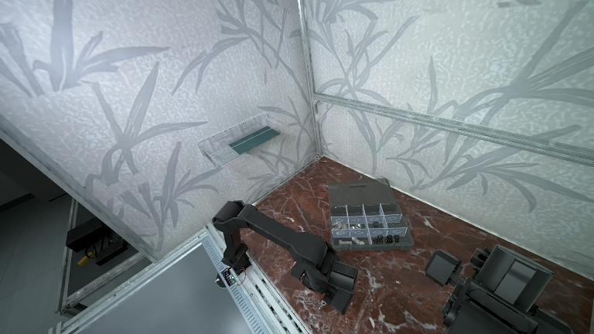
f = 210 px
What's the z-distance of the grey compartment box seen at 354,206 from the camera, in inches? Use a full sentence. As far as I can tell, the grey compartment box seen at 354,206 is 36.3 in from the camera.
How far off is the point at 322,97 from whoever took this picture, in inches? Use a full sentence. The distance between the lens and the point at 322,97 is 42.5 in.
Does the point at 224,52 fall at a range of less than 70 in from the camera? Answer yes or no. Yes
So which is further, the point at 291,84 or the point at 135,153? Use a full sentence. Seen from the camera, of the point at 291,84 and the point at 135,153 the further one is the point at 291,84.
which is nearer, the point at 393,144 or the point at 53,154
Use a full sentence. Depth-wise, of the point at 393,144 and the point at 53,154, the nearer is the point at 53,154.
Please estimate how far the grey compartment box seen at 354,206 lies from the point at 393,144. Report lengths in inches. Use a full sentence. distance from the grey compartment box seen at 354,206 to the point at 393,144 is roughly 13.3 in
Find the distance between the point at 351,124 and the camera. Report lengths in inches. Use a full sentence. The distance between the camera and the point at 351,124 comes out to 42.3 in.
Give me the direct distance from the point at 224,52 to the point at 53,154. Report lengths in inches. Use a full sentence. Measured point to point, the point at 224,52 and the point at 53,154 are 24.2 in apart.
